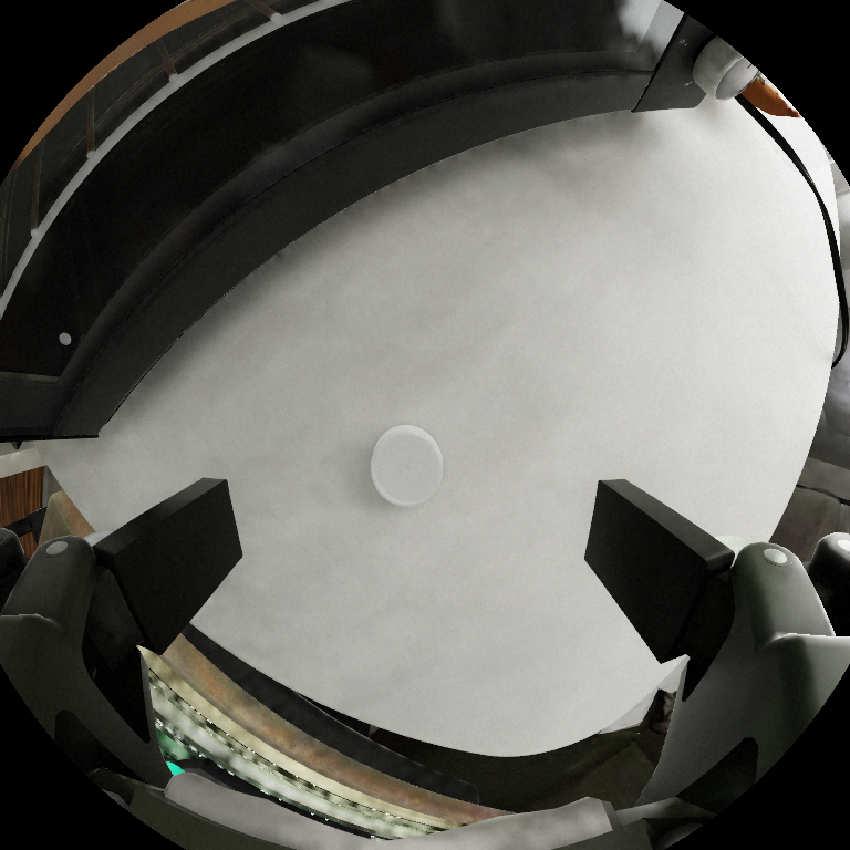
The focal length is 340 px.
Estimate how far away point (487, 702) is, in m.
0.142
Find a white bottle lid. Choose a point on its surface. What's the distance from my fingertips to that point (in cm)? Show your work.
Where the fingertips would meet: pixel (413, 507), depth: about 8.3 cm
White bottle lid: pixel (411, 468), depth: about 11.6 cm
Ahead = object depth - fingertip depth = 11.6 - 8.3 = 3.3 cm
Right of the fingertips: about -0.2 cm
Down from the fingertips: about -0.6 cm
Distance = sqrt(ahead^2 + right^2 + down^2) = sqrt(3.3^2 + (-0.2)^2 + (-0.6)^2) = 3.4 cm
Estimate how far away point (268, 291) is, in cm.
11.6
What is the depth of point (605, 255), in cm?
11.4
